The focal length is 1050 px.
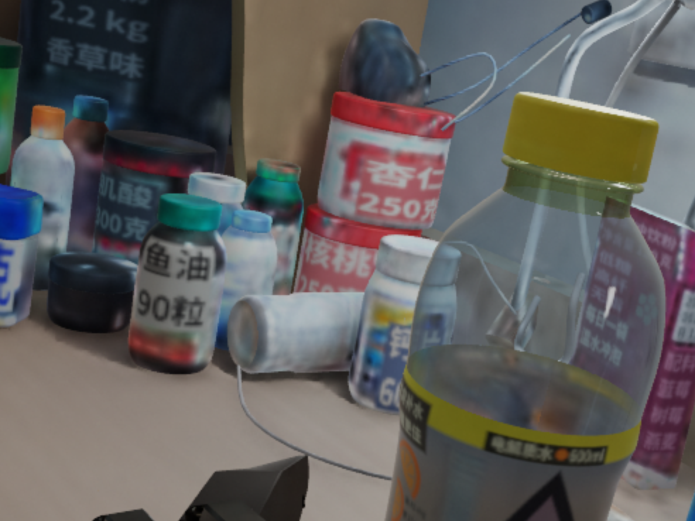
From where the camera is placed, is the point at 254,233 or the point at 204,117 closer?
the point at 254,233

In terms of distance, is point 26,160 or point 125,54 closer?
point 26,160

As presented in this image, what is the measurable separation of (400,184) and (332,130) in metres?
0.069

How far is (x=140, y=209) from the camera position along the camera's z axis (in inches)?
31.87

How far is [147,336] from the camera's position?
2.242ft

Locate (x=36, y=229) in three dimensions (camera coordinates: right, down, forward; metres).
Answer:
(-0.206, -0.020, 0.730)

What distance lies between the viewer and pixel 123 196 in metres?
0.811

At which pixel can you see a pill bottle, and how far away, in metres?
(164, 329), 0.679 metres

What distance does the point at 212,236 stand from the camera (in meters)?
0.684

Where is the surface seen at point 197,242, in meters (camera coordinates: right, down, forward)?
(-0.093, -0.011, 0.674)

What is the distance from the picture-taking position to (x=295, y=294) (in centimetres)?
72.6

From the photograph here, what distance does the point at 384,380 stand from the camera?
67.4cm

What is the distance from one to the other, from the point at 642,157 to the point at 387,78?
0.552 metres

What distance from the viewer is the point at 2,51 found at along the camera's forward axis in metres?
0.746

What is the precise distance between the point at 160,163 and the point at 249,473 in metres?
0.632

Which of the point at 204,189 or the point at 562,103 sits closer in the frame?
the point at 562,103

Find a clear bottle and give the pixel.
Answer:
[519,288]

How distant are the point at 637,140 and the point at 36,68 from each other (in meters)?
0.798

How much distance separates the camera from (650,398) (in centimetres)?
62.0
